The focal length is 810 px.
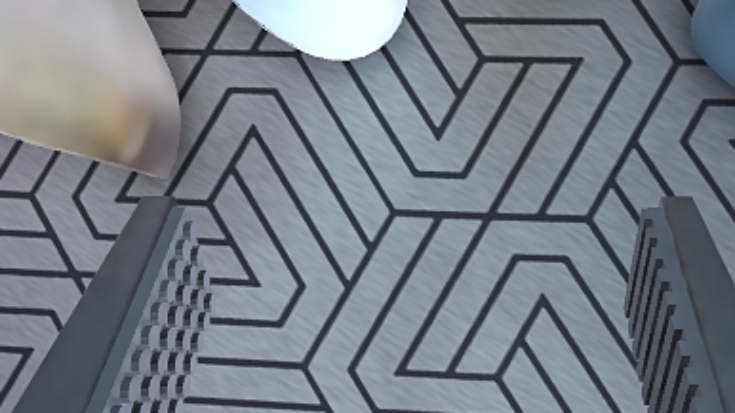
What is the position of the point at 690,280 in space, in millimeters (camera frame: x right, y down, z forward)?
(42, 10, 103)

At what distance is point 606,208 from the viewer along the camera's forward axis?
0.808 feet

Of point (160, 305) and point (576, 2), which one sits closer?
point (160, 305)

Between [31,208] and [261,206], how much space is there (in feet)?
0.259

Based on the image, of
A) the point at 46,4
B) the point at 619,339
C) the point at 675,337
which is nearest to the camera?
the point at 675,337

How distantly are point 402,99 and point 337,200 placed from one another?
39 mm

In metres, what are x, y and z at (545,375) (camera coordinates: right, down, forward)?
(0.055, 0.052, 0.248)

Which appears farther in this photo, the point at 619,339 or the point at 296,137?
the point at 296,137

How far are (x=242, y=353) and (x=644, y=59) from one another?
15.8 centimetres

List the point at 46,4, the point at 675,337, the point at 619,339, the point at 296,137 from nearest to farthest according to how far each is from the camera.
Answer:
1. the point at 675,337
2. the point at 46,4
3. the point at 619,339
4. the point at 296,137

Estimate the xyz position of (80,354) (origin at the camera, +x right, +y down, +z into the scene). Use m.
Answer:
(-0.034, 0.018, 0.102)

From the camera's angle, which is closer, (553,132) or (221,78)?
(553,132)

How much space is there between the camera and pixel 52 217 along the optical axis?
284 mm

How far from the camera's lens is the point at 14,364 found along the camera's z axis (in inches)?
11.18

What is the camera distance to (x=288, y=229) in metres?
0.267

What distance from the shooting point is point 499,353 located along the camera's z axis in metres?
0.251

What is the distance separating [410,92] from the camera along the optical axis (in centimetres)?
26.0

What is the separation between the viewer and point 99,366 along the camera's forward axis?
0.332 ft

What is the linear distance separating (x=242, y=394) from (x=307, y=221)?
0.059 metres

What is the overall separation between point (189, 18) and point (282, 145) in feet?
0.178

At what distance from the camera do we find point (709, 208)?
0.787ft

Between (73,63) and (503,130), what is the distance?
12.4 centimetres

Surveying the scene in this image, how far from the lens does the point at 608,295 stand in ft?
0.805
